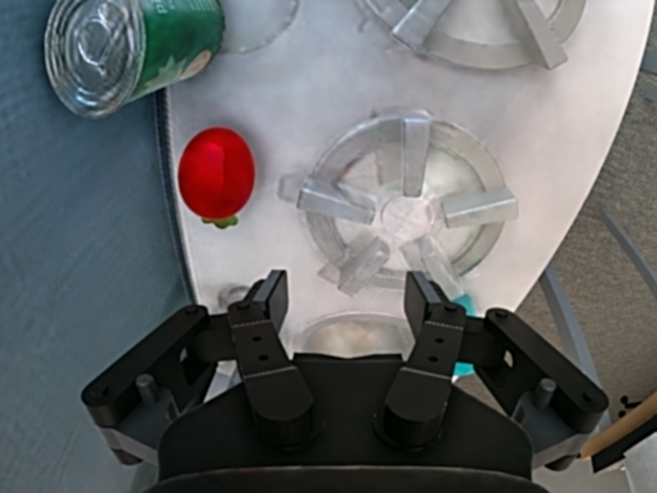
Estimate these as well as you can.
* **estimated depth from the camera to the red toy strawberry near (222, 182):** 15.9 centimetres
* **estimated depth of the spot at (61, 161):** 12.9 centimetres
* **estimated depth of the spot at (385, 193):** 19.2 centimetres
